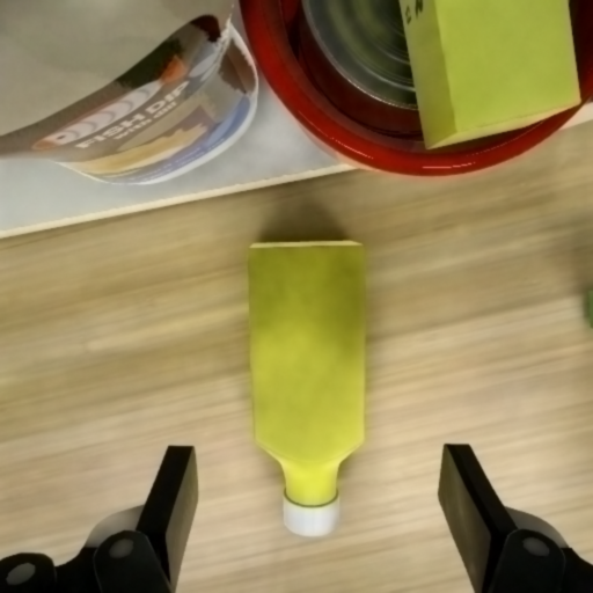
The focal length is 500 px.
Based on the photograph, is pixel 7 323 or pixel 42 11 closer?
pixel 42 11

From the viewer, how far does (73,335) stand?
0.248m

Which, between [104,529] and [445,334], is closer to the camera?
[104,529]

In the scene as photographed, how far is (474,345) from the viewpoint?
0.819ft

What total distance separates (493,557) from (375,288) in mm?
144

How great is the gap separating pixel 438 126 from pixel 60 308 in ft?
0.679

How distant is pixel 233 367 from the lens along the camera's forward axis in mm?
251

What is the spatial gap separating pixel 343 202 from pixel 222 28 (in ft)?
0.478

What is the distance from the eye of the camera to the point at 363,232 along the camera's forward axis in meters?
0.241

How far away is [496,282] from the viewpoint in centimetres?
24.5

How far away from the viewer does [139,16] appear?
0.073 m

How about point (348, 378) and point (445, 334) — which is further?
point (445, 334)

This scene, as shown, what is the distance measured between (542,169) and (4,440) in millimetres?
301

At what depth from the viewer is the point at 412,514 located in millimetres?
264

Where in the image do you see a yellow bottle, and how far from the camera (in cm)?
[328,361], 20.5 cm

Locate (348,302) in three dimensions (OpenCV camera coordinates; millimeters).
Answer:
(21, 3, 201)

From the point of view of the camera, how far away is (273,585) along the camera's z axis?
10.62 inches

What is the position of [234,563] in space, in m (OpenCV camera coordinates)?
(-0.033, 0.144, 0.268)
